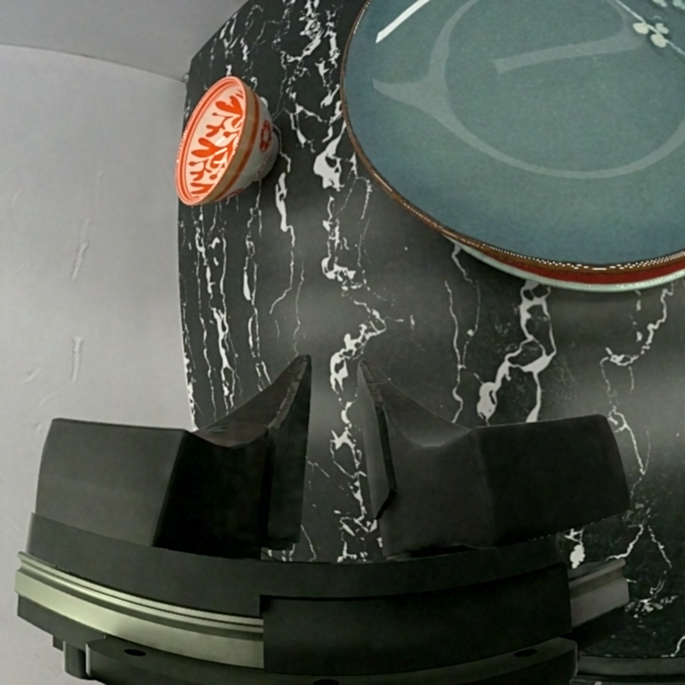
Tell me if the tool tip is pointed at the surface at (314, 108) with no more than 2 centimetres of miss.
Nope.
In which direction and by how much should the end effector translate sideways to align with the orange bowl near (212, 145)? (in centimetres)
11.6 to the left
gripper has to go left to reach the surface at (278, 290)?
Yep.
The surface at (591, 217): nearer than 20 centimetres to the end effector's fingertips?
Yep.
